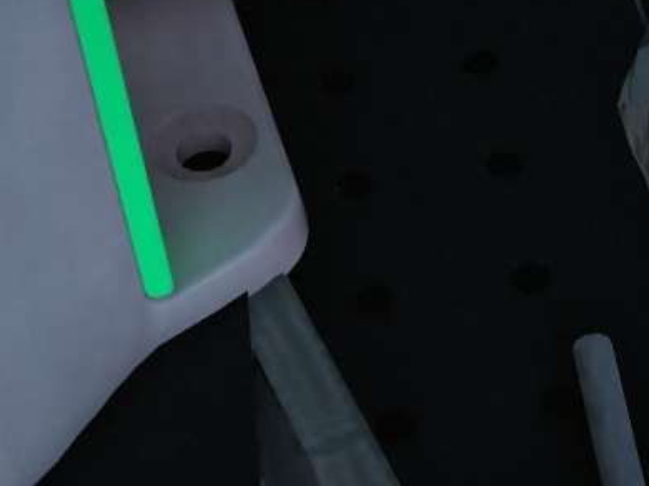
How far does point (207, 436) lie from the point of view of this shot?
It's about 281 mm away.
Along the optical axis, what's the offset from point (37, 415) to point (420, 160)?
63 mm, approximately.
Could you check if point (270, 193) is closer to the camera than 200 mm? True or false?
false
How far does point (569, 415) lie from the point of view of this shot?
301 mm from the camera.
Does the gap between the lens and point (80, 232) exceed 400 mm? True or false?
false
Find the real distance, not the image one, between point (80, 232) and point (420, 160).
It's about 85 mm.
Camera distance of point (525, 378)?
307 mm, roughly.
